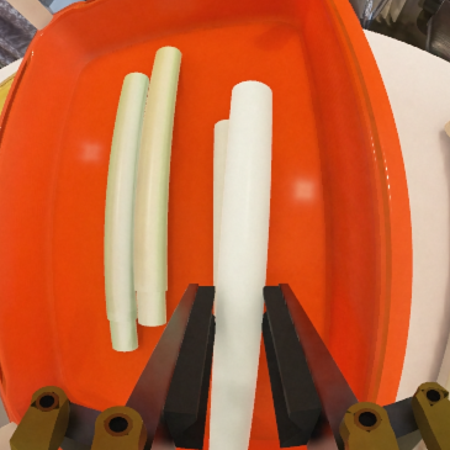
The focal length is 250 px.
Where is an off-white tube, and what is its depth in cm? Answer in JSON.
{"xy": [148, 194], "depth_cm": 16.2}
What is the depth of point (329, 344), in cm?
15.7
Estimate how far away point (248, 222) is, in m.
0.105
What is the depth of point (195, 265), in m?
0.178
